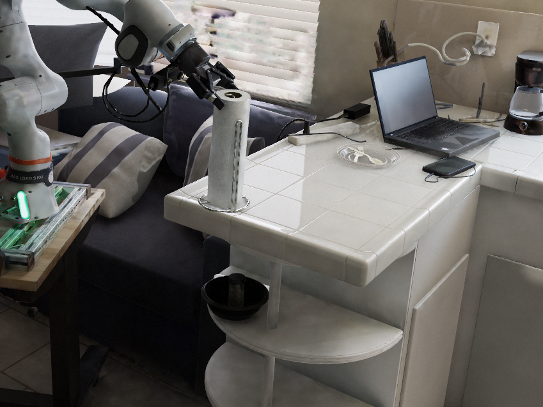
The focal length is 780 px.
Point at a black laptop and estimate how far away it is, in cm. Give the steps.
Position in the image: (407, 99)
Opposite edges: (376, 68), (461, 153)
Size in pixels = sqrt((461 - 376)**2 + (153 - 68)**2) = 120 px
True size ~ 37.1 cm
Depth = focal length * true size / size in pixels = 780 * 37.1 / 120 = 241.2 cm
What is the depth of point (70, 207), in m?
2.288
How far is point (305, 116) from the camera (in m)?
3.229
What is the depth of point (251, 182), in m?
2.092
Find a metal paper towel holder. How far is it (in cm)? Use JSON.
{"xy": [234, 211], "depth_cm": 189.6}
